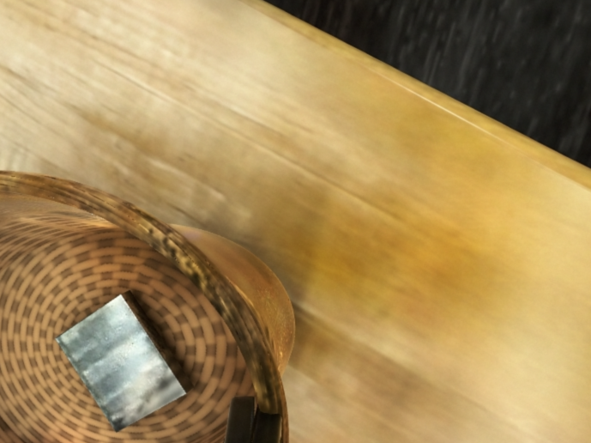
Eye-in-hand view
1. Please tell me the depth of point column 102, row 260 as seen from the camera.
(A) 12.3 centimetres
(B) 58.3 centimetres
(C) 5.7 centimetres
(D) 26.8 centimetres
D
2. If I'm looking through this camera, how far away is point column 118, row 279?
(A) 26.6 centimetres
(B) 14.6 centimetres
A
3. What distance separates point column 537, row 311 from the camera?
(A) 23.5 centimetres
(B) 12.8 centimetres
A
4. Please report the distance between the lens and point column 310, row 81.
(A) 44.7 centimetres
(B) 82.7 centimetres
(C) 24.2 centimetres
C
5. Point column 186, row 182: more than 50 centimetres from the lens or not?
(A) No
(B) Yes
A
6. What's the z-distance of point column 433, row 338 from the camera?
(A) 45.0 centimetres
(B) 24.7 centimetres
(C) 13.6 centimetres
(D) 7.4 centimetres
B
